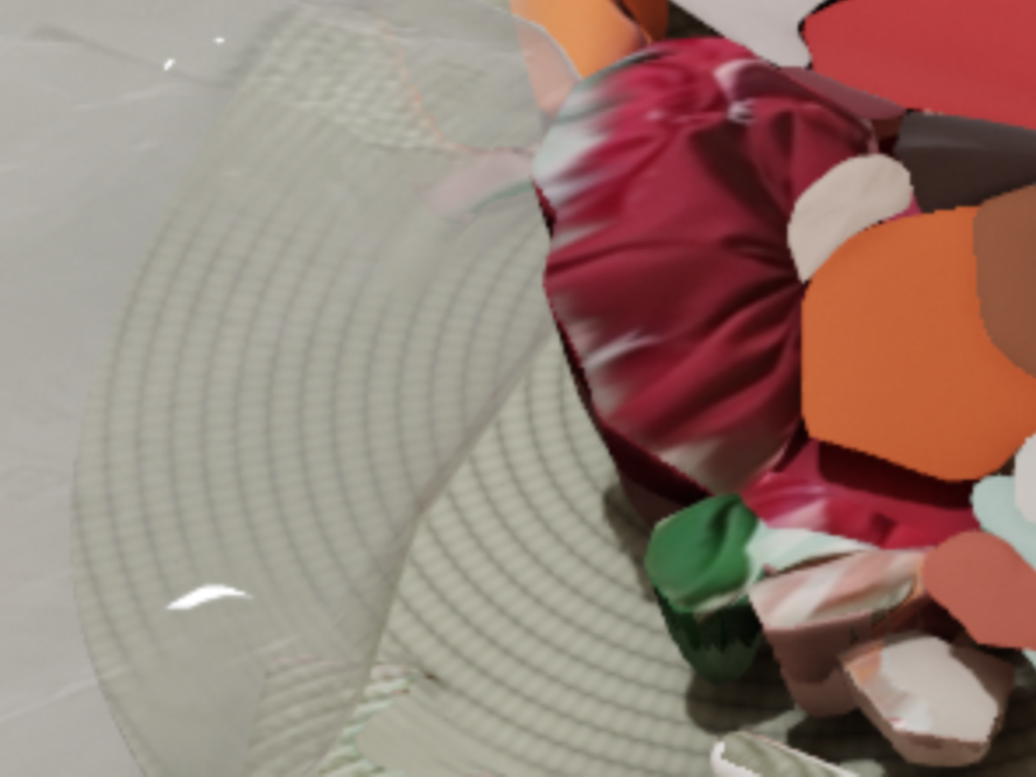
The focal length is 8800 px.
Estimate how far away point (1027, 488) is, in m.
1.908
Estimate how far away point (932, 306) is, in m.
1.925
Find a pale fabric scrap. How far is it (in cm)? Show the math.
Position in the image: (817, 600)
Edge pixels: (766, 638), (920, 572)
Apparent size = √((920 - 766)² + (638 - 572)²) = 168 px
Physical size ≈ 3.6 cm
Distance from the camera = focal length × physical size / apparent size = 8800 × 3.6 / 168 = 188.6 cm
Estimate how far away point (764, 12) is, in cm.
202.7
